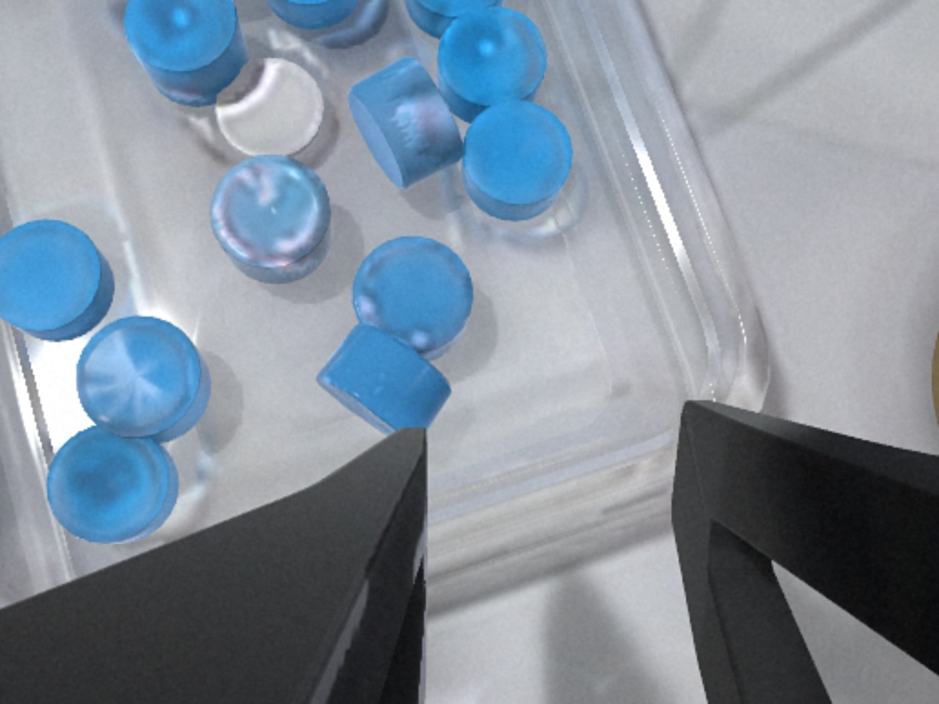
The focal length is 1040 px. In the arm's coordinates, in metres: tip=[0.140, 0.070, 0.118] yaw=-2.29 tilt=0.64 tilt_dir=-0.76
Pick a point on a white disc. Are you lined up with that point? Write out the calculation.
White disc: pixel (257, 97)
Where the gripper would land, going straight down: (516, 493)
Offset right in the image ~ -0.041 m
Offset up in the image ~ 0.070 m
Image right, in the arm's axes = (cos(yaw), sin(yaw)) = (cos(-2.29), sin(-2.29)) = (-0.659, -0.752)
Image up, in the arm's axes = (-sin(yaw), cos(yaw)) = (0.752, -0.659)
Move = offset right * image right + offset up * image up = -0.041 * (-0.659, -0.752) + 0.070 * (0.752, -0.659) = (0.080, -0.015) m
New position = tip + move = (0.140, 0.070) + (0.080, -0.015) = (0.220, 0.055) m
Length of the move = sqrt(0.080**2 + (-0.015)**2) = 0.081 m
Lined up (within 0.02 m)? 0.081 >= 0.02, so no
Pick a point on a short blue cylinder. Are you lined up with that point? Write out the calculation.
Short blue cylinder: pixel (106, 502)
Where the gripper would land, going straight down: (516, 493)
Offset right in the image ~ -0.062 m
Offset up in the image ~ -0.001 m
Image right, in the arm's axes = (cos(yaw), sin(yaw)) = (cos(-2.29), sin(-2.29)) = (-0.659, -0.752)
Image up, in the arm's axes = (-sin(yaw), cos(yaw)) = (0.752, -0.659)
Move = offset right * image right + offset up * image up = -0.062 * (-0.659, -0.752) + (-0.001) * (0.752, -0.659) = (0.040, 0.047) m
New position = tip + move = (0.140, 0.070) + (0.040, 0.047) = (0.180, 0.117) m
Length of the move = sqrt(0.040**2 + 0.047**2) = 0.062 m
Lined up (within 0.02 m)? 0.062 >= 0.02, so no
